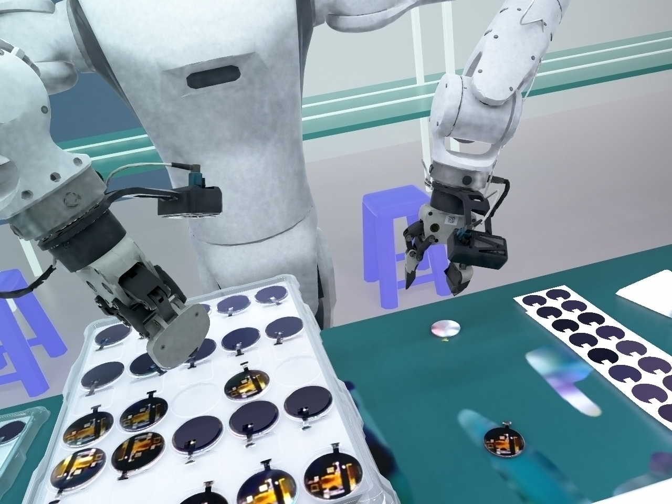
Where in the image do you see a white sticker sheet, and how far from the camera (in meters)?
(563,314), 0.820 meters

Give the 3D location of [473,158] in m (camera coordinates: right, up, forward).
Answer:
(0.181, 0.122, 0.689)

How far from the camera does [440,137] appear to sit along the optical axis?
2.187ft

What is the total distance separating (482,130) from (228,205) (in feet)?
1.279

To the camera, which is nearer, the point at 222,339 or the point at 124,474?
the point at 124,474

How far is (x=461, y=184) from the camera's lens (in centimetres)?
66.8

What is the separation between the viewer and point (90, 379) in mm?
568

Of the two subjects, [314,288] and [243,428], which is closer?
[243,428]

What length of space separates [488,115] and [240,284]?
464 mm

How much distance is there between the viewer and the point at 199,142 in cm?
74.8

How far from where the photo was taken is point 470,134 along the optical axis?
2.162ft

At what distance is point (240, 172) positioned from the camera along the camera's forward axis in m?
0.787

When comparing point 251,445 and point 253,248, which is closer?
point 251,445

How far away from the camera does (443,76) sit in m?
0.663

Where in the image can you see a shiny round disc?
(443,326)

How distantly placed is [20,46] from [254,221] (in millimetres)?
384

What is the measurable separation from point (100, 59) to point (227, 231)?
29.7 cm

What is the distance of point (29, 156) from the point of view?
1.214ft

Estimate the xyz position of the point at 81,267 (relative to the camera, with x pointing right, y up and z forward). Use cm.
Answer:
(-20.2, -1.2, 41.8)
